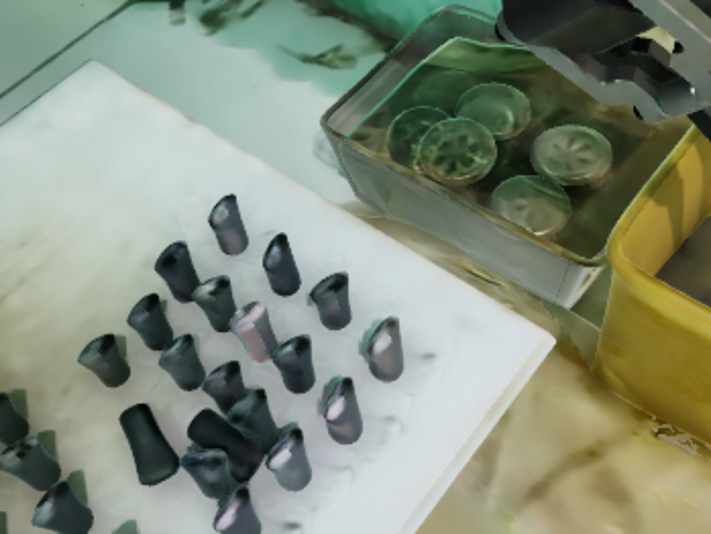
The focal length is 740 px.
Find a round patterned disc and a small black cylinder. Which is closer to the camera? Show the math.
Round patterned disc: pixel (459, 141), depth ≈ 37.0 cm
Small black cylinder: pixel (227, 217), depth ≈ 25.4 cm
Comparison: 25.4 < 37.0
Closer to the camera: small black cylinder
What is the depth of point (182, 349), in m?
0.226
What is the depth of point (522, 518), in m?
0.288
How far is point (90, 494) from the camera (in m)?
0.230
